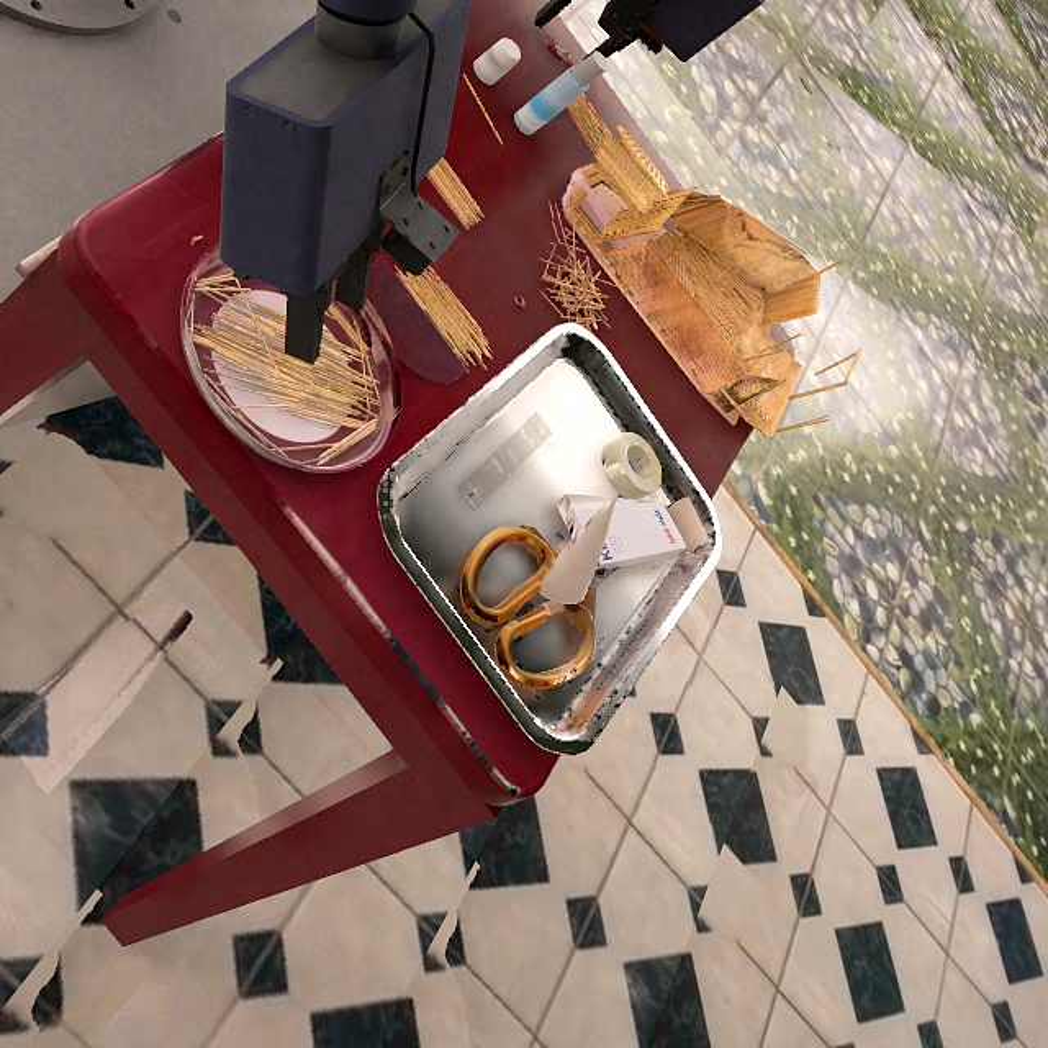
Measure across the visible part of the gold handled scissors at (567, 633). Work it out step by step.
Real size ≈ 4.9 cm
Edge pixels: (548, 601), (587, 666)
Apparent size = √((587 − 548)² + (666 − 601)²) = 76 px
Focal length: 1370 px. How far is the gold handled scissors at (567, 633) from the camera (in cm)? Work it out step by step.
Distance from the camera = focal length × real size / apparent size = 1370 × 4.9 / 76 = 88.3 cm
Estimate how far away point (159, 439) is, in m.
0.799
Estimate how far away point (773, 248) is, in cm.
119.9
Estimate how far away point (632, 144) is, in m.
1.085
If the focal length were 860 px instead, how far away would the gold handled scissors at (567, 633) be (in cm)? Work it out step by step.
Distance from the camera = focal length × real size / apparent size = 860 × 4.9 / 76 = 55.4 cm
